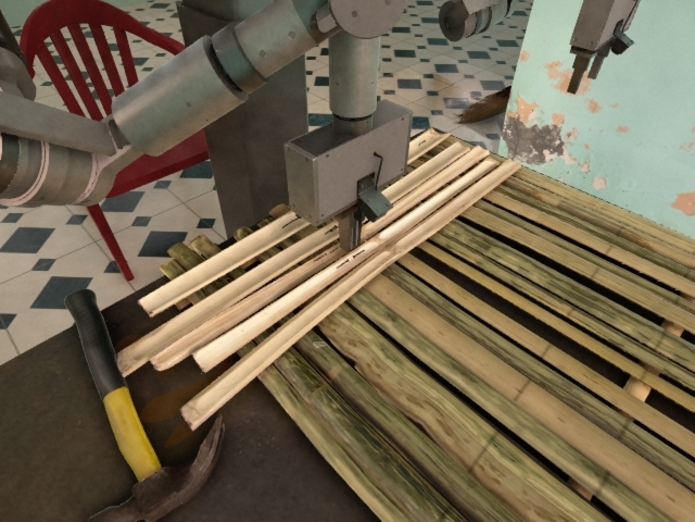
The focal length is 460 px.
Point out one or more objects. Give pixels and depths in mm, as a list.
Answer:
- red chair (57, 16): 1247 mm
- pale bamboo slat (137, 352): 500 mm

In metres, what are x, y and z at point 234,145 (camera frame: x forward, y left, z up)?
(0.858, 0.213, 0.217)

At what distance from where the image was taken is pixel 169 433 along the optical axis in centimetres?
46.0

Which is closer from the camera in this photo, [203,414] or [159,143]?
[159,143]

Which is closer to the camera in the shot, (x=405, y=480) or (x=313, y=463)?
(x=405, y=480)

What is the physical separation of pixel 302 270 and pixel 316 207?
13.8cm

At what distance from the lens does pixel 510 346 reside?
51.7 centimetres

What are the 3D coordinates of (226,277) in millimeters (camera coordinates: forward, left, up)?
(604, 160, -22)

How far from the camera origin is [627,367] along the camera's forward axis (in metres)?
0.50

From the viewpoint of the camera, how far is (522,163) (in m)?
1.60

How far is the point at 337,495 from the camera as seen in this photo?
1.376ft

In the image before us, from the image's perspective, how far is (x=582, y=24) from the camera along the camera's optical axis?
74.4cm

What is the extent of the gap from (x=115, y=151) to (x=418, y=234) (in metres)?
0.39

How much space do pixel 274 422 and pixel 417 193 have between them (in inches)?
16.25

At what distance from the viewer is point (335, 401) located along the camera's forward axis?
46.1 cm

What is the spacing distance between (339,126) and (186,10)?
46.3 cm

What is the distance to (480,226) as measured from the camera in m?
0.70

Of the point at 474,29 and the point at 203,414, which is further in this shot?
the point at 474,29
